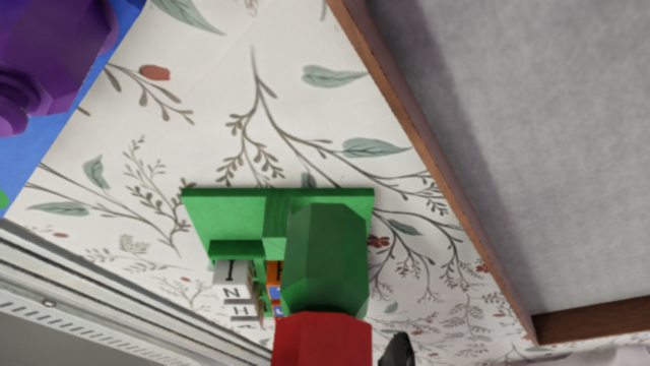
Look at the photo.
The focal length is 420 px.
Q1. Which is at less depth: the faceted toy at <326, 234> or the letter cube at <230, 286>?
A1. The faceted toy

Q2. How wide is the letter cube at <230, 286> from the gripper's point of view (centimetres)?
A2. Around 2.4 cm

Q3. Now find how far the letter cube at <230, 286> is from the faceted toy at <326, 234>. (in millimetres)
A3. Around 148 mm

